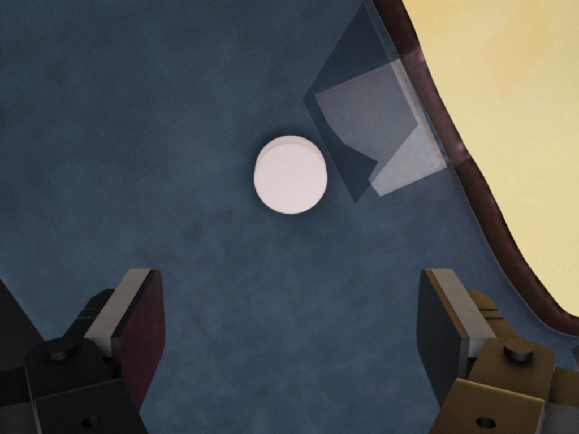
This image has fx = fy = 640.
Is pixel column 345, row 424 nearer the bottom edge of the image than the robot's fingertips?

Yes.

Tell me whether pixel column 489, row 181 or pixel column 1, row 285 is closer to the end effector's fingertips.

Pixel column 489, row 181.

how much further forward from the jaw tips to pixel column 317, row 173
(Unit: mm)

124 mm.

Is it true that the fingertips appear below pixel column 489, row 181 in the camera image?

Yes.

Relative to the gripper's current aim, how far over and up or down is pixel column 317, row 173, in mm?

Right 11 mm, up 4 mm.

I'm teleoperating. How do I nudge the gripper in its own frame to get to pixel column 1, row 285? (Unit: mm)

Left 207 mm, down 115 mm, forward 276 mm.

